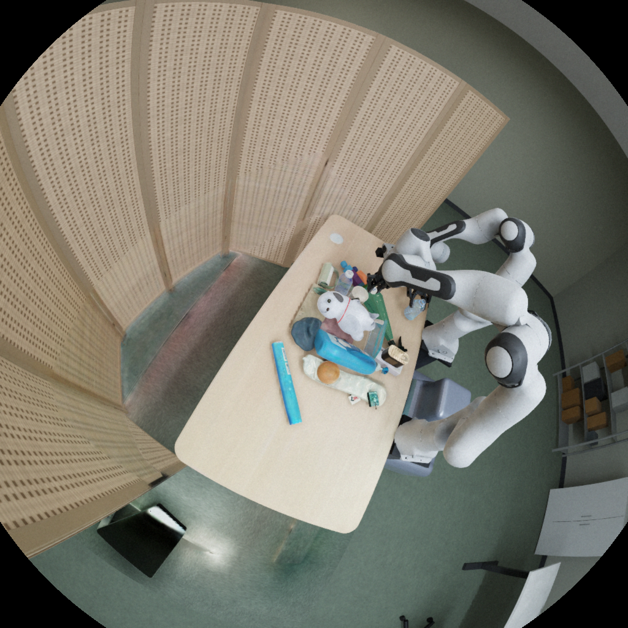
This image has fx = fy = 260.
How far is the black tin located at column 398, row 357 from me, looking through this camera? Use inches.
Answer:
37.6 inches
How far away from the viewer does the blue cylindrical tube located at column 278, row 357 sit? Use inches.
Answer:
34.4 inches
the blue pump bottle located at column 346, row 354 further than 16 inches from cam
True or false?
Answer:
true
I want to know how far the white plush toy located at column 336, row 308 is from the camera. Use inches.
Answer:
36.9 inches
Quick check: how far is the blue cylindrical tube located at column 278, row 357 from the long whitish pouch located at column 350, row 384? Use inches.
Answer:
11.1 inches
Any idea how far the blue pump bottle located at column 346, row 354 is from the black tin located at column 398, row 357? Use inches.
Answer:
9.1 inches
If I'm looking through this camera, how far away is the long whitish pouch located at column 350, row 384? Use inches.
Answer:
36.4 inches
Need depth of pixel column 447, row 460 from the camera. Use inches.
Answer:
22.8 inches
